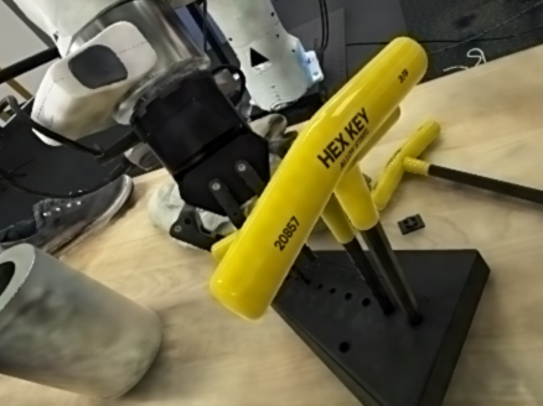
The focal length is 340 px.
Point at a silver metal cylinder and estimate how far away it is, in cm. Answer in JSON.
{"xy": [0, 321], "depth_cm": 25.8}
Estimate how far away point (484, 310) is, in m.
0.269
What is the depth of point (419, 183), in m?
0.373
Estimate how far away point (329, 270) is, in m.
0.316
